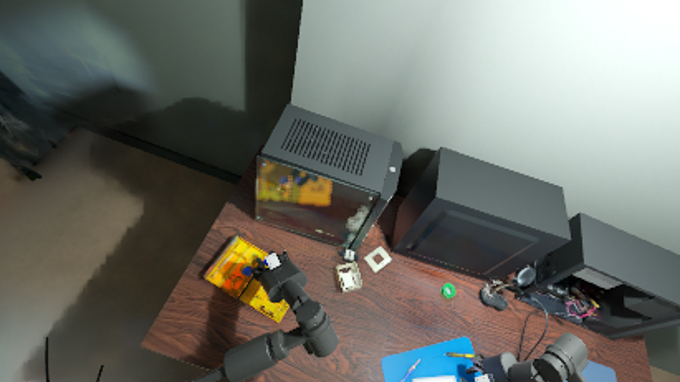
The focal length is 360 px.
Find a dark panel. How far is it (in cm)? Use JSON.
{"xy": [478, 224], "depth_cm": 99.9}
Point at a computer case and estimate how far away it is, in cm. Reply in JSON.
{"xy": [308, 172], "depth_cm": 91.7}
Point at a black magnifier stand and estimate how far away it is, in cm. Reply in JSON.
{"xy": [528, 273], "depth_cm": 107.7}
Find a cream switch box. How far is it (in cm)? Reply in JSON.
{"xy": [348, 275], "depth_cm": 117.4}
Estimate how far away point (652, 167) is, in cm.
101.1
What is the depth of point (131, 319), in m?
1.566
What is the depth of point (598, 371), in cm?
116.6
